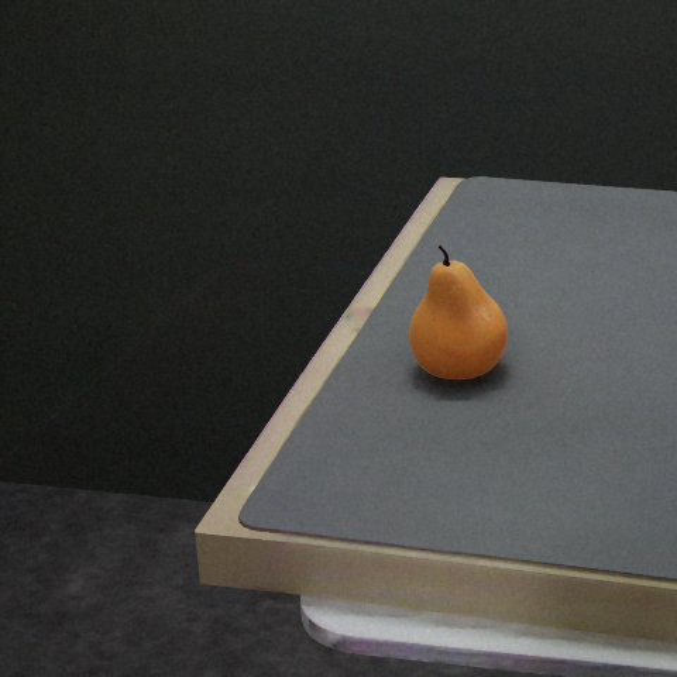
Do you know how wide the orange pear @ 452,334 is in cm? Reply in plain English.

Roughly 7 cm.

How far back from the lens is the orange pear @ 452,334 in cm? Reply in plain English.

Looks like 165 cm.

